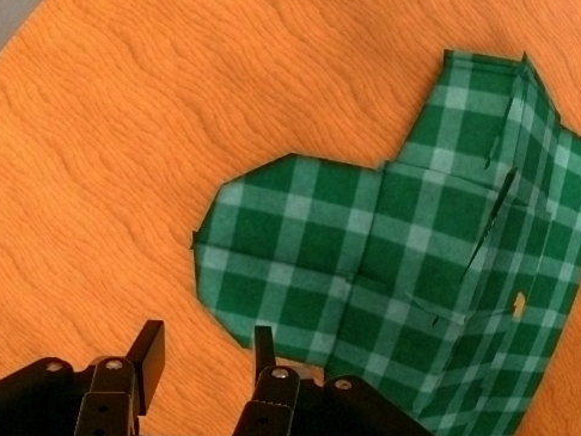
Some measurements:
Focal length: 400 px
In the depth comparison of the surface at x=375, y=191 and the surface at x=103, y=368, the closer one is the surface at x=103, y=368.
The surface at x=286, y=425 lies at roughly 8.1 cm from the camera.
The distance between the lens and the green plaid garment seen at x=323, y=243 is 24.3 cm.
